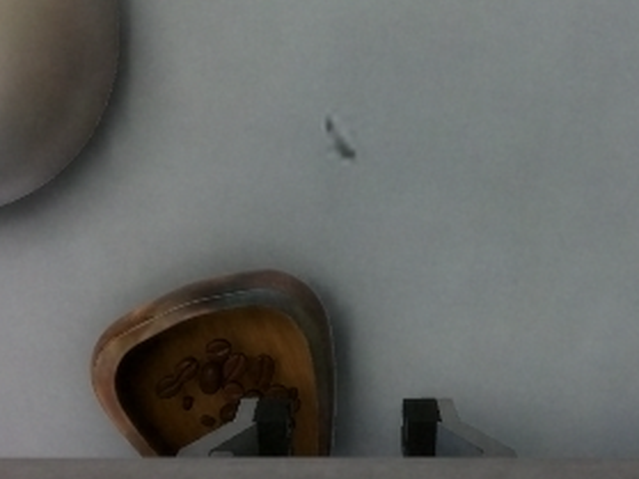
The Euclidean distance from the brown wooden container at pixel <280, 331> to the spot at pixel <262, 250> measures three centimetres.
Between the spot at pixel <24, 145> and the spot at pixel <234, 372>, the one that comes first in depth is the spot at pixel <24, 145>.
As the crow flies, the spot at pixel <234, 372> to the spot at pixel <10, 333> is eight centimetres.
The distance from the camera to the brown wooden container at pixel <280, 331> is twenty-four centimetres.
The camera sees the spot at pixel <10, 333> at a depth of twenty-four centimetres.
